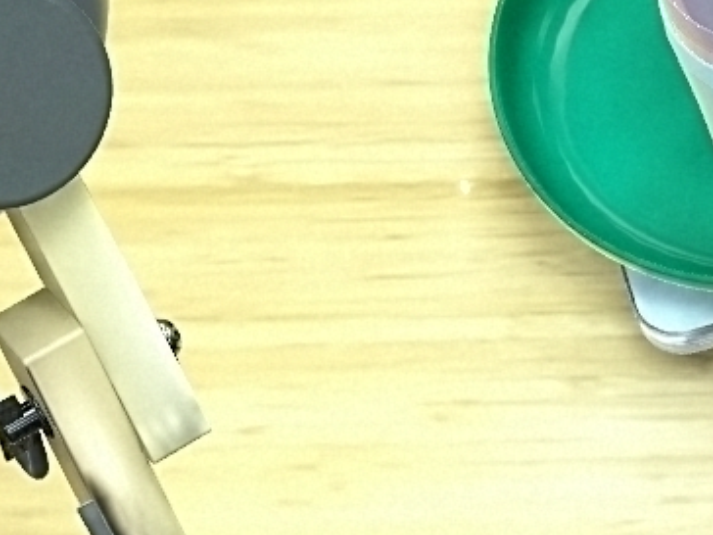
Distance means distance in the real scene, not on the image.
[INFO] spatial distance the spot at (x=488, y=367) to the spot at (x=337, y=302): 0.06 m
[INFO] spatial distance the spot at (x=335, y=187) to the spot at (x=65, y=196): 0.53 m
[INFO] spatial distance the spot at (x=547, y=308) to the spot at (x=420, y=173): 0.07 m
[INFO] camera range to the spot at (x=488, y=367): 1.63 m
